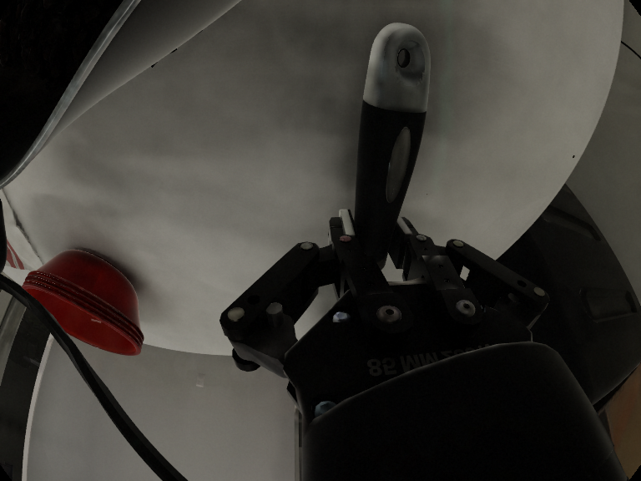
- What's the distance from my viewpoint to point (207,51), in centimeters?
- 10.6 centimeters.
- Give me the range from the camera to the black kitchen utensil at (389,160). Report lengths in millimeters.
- 110 millimeters.
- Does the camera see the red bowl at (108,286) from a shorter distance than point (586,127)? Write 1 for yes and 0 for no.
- 0
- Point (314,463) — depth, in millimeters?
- 40 millimeters.
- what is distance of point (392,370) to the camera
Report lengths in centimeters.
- 6.5 centimeters.
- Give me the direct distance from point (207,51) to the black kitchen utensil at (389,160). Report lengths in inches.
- 4.2 inches.
